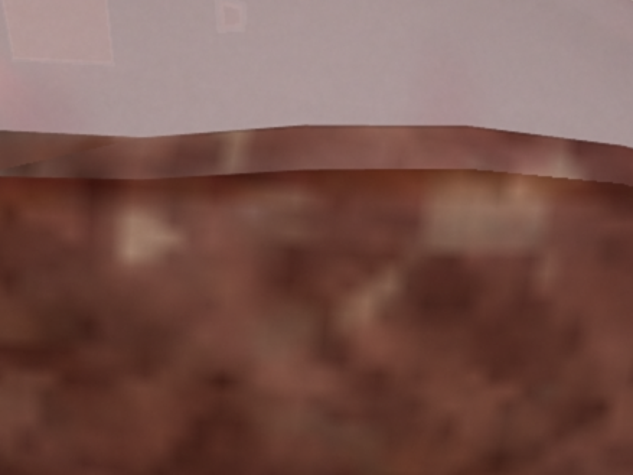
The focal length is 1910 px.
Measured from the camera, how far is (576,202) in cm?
8.1

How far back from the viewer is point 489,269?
8.2 centimetres

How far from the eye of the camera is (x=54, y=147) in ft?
0.264

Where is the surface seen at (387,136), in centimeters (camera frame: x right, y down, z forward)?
(0.3, -0.4, 8.1)

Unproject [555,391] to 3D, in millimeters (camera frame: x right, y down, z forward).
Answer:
(11, 7, 85)

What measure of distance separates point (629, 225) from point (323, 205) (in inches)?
0.52

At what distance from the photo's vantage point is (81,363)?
0.274 ft

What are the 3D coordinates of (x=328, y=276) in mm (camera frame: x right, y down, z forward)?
(0, 2, 81)

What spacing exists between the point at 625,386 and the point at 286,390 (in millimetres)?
15

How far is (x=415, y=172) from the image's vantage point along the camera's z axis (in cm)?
8.0

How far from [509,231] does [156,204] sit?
1.5cm

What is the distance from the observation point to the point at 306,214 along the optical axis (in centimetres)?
8.0

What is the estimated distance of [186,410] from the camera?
84mm

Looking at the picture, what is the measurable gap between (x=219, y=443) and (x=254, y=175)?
13 mm

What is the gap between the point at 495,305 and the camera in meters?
0.082

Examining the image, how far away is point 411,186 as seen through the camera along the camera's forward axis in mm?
80
